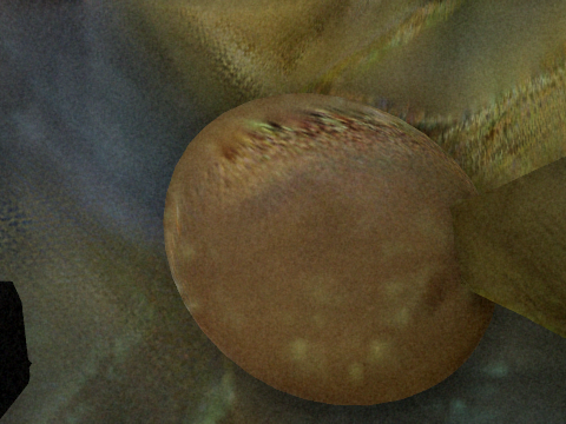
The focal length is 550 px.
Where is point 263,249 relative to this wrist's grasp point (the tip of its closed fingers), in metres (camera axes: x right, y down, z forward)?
(-0.007, -0.010, 0.005)

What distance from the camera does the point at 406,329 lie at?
77mm

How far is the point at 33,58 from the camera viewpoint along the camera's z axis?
0.112 metres

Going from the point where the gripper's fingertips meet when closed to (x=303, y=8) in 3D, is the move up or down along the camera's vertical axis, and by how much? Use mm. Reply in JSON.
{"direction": "up", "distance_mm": 52}

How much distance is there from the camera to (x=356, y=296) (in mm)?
74

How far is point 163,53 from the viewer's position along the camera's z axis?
10.6 cm

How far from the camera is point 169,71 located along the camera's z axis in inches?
4.23

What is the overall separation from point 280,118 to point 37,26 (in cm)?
6.2

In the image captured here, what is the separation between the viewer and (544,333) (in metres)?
0.108

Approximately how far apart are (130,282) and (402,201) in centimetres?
6.2

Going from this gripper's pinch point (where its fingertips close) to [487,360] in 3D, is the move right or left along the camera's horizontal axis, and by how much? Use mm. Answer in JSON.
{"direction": "right", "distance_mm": 37}

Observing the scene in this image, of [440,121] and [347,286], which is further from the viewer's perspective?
[440,121]

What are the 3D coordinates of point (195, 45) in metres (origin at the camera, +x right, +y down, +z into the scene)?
(-0.017, -0.032, 0.105)

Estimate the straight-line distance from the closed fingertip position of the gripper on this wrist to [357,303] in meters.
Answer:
0.009

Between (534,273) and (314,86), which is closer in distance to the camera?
(534,273)

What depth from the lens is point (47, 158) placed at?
115mm

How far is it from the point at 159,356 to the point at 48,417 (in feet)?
0.072

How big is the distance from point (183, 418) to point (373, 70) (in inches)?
2.83

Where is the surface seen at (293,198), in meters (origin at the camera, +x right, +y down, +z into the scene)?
(0.001, -0.002, 0.074)

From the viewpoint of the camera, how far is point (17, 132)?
0.114m

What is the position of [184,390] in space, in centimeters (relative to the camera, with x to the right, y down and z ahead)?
(-1.8, 3.3, 10.2)

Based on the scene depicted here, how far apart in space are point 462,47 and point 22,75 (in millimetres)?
87

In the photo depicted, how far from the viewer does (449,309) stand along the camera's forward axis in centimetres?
7.9

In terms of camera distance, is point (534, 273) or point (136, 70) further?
point (136, 70)
